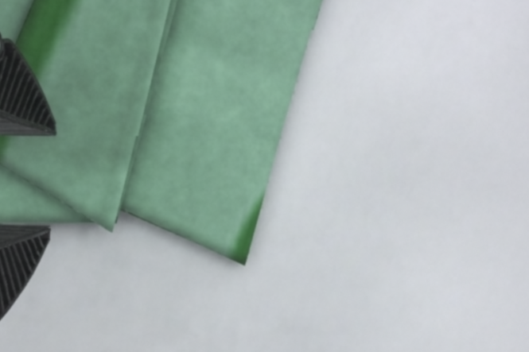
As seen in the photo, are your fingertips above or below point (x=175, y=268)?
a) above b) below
a) above
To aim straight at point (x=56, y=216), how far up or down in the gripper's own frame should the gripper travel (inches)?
down 0.7in
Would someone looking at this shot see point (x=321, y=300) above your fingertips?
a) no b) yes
a) no
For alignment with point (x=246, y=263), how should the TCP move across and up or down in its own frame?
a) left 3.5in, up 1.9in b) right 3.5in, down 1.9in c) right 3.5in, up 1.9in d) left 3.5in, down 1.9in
b) right 3.5in, down 1.9in
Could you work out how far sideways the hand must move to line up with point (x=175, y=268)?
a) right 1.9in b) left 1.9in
a) right 1.9in
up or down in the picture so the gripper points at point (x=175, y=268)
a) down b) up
a) down
